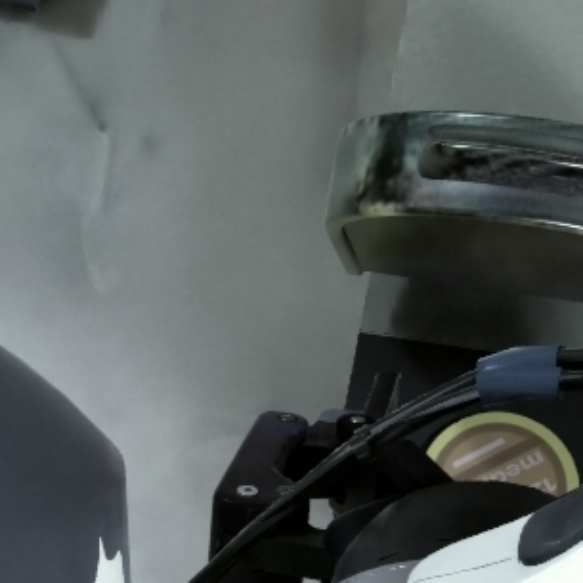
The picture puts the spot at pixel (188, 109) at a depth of 40 inches.
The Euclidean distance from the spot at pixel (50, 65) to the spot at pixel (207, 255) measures 5 inches.
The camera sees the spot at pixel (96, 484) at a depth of 12 inches.
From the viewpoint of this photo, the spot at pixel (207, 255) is 39 inches away.
